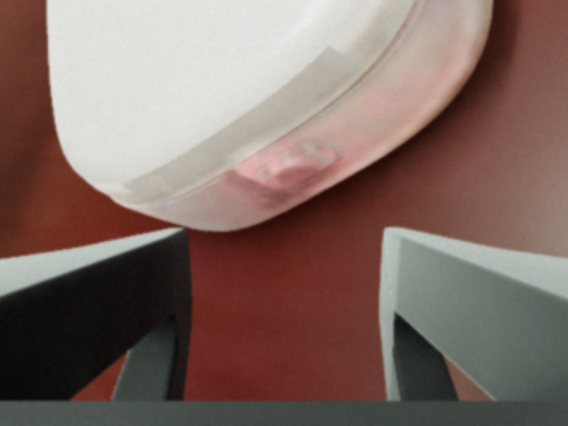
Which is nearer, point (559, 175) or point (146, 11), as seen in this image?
point (559, 175)

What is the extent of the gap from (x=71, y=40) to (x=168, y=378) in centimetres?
13.4

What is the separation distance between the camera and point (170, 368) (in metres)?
0.098

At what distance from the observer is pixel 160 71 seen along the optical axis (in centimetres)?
17.7

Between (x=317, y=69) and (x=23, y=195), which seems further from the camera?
(x=23, y=195)

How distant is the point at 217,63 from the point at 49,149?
14.4 cm

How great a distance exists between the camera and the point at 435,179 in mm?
181

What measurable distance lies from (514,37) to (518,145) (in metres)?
0.026

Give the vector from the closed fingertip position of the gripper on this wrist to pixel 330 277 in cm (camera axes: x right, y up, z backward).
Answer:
(1.1, -0.8, -7.9)

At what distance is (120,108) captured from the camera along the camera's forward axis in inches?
7.22

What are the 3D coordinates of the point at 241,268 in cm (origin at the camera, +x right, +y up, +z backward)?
(-1.2, -1.5, -21.2)

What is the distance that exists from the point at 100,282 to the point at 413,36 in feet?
0.358

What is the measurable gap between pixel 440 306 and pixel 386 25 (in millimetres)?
94

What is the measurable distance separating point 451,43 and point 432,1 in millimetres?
12

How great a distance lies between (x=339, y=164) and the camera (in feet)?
0.606

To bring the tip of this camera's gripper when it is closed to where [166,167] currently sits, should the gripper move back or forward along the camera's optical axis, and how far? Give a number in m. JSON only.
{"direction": "forward", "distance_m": 0.063}

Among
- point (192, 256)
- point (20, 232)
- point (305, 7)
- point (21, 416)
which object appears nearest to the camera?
point (21, 416)

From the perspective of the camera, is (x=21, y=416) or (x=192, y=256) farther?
(x=192, y=256)

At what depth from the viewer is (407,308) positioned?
0.089m

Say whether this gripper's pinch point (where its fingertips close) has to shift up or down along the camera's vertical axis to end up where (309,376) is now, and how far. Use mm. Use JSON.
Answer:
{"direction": "down", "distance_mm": 31}

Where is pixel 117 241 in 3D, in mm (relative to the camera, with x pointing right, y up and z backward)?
(-18, -3, -86)

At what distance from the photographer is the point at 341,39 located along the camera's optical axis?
15.3 cm

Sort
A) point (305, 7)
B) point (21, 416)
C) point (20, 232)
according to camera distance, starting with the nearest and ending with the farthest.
point (21, 416), point (305, 7), point (20, 232)

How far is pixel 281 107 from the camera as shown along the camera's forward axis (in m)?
0.162

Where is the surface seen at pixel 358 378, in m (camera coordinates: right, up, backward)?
(0.017, -0.038, -0.180)

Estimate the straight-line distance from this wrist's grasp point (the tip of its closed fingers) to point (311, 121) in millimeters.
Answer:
60

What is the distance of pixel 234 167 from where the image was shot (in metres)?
0.178
